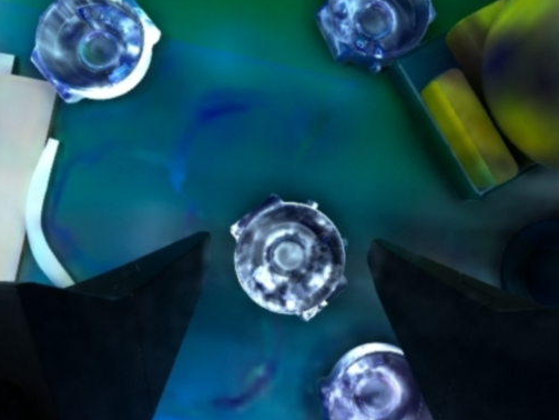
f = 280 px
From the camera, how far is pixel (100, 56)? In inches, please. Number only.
4.8

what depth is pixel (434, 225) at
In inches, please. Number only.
5.0

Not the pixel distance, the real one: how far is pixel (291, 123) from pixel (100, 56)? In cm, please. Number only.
8.8

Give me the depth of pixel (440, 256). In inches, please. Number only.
5.0

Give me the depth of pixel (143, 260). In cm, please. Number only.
7.3

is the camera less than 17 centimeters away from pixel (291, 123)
Yes

